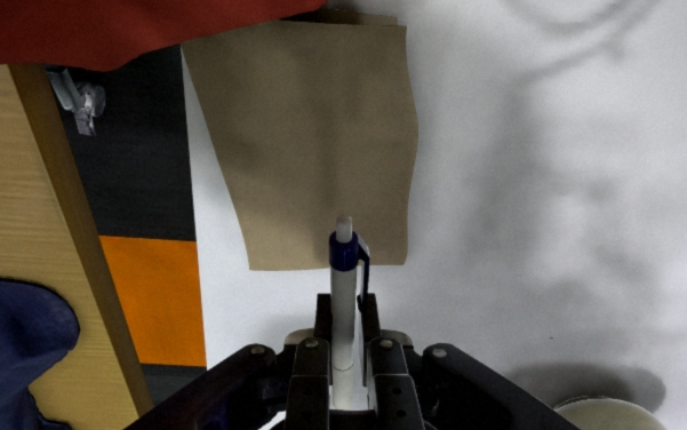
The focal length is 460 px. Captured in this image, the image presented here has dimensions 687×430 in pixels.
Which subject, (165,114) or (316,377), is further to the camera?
(165,114)

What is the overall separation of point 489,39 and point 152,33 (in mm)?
149

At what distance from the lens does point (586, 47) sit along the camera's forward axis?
0.22 m

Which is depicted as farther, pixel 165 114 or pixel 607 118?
pixel 165 114

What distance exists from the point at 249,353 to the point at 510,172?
0.18 meters

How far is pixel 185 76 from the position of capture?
0.758ft

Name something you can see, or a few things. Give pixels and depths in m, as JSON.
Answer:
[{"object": "white pen", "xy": [341, 280], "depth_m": 0.172}]

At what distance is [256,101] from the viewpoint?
9.16 inches

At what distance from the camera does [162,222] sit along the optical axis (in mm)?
1234

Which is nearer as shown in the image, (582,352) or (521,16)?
(521,16)

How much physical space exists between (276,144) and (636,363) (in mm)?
346

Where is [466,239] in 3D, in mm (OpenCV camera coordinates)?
(79, 16, 300)

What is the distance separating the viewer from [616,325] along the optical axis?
0.35m

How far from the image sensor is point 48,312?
333 mm

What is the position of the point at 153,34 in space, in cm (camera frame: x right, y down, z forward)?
(-7.0, -6.6, 16.9)

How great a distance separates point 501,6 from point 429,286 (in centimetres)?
18.7

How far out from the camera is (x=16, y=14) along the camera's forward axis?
165mm

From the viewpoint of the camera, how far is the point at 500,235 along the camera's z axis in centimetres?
29.8
